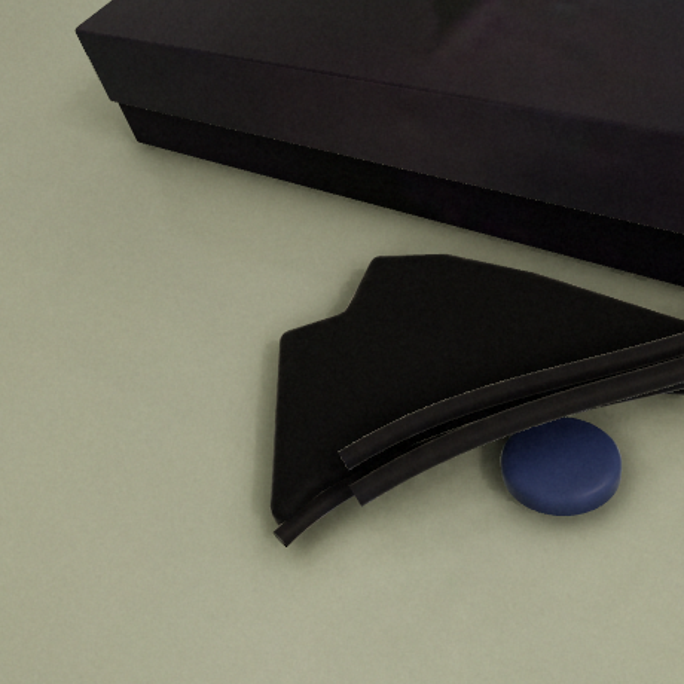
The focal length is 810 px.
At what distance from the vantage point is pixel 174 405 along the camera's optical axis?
279 mm

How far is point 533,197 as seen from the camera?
0.875 ft

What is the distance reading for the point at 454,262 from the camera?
273mm

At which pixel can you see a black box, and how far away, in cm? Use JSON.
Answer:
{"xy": [481, 34], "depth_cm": 27.9}

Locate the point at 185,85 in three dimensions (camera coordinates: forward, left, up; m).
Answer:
(0.342, 0.063, 0.103)

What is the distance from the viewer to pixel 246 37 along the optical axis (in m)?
0.32

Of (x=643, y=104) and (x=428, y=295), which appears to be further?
(x=428, y=295)

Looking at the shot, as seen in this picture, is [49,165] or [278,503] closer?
[278,503]

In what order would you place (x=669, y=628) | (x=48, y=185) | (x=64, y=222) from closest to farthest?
(x=669, y=628) < (x=64, y=222) < (x=48, y=185)

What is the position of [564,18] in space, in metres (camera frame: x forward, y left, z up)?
(0.273, -0.073, 0.105)

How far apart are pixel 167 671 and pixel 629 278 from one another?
0.617 ft

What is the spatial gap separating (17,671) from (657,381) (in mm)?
193

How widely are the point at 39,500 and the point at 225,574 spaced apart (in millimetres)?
77

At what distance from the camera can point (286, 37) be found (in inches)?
12.26

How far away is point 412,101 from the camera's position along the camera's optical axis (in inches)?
10.66

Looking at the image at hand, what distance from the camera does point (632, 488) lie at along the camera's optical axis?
0.704ft

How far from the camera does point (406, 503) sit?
22.9cm

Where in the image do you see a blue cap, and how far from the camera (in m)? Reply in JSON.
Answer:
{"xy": [576, 482], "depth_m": 0.209}

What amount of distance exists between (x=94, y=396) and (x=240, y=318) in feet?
0.19
